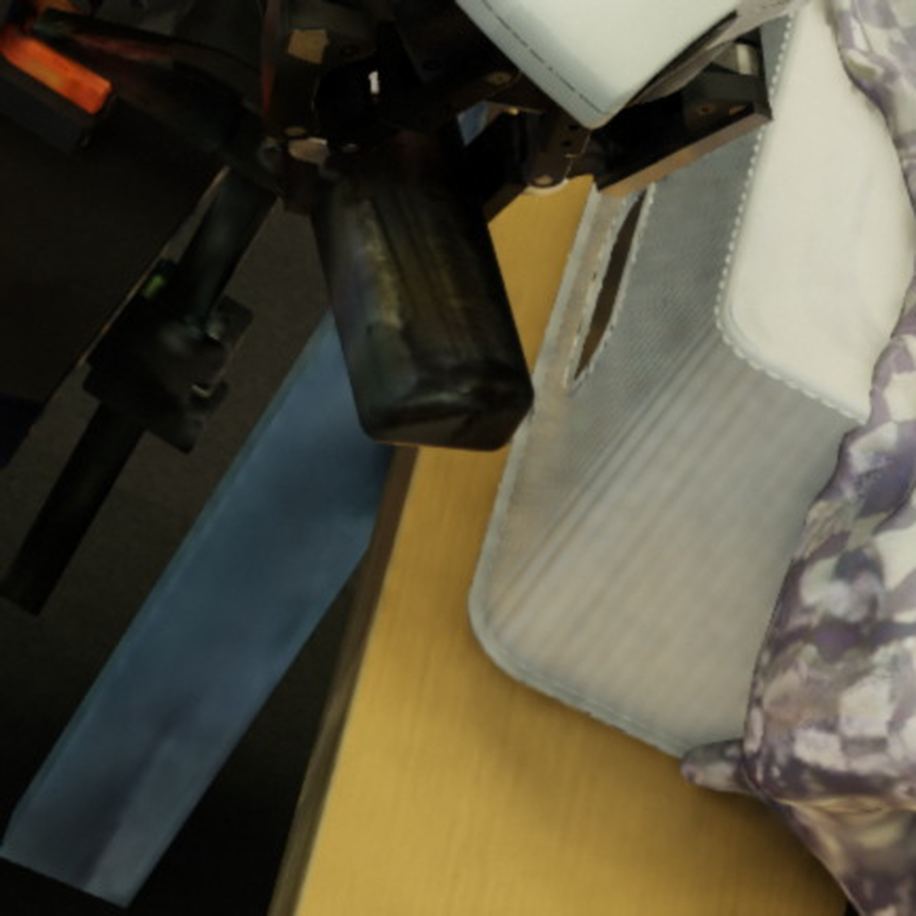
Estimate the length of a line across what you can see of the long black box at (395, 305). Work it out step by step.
Physical span ~ 4.7 cm
Endpoints: (335, 323), (502, 276)
Span in pixels = sqrt((502 - 335)**2 + (323 - 276)**2) = 173 px
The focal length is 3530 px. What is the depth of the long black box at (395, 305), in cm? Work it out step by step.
Depth = focal length * physical span / span in pixels = 3530 * 4.7 / 173 = 95.9 cm
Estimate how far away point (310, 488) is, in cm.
170.4
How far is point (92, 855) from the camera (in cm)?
190.9
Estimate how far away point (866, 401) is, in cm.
107.3
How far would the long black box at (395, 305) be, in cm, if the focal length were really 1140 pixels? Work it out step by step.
Depth = focal length * physical span / span in pixels = 1140 * 4.7 / 173 = 31.0 cm
